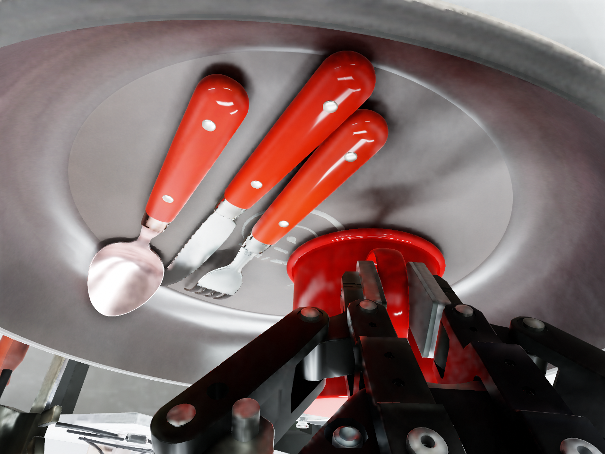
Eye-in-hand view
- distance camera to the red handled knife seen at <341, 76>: 117mm
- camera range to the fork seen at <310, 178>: 155mm
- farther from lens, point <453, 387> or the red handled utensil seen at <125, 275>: the red handled utensil seen at <125, 275>
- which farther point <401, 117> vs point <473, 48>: point <401, 117>
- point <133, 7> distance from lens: 62mm
